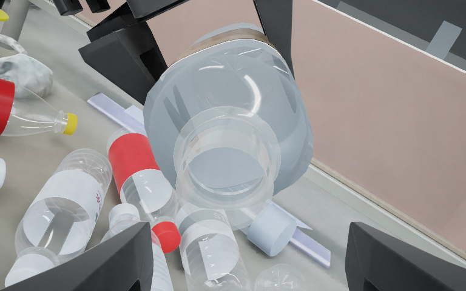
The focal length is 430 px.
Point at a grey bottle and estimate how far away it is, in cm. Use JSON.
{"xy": [229, 130], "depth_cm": 12.6}
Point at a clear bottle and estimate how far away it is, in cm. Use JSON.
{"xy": [22, 120], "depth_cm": 51.2}
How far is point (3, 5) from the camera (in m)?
1.138
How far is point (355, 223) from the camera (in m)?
0.101
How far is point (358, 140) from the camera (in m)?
0.573
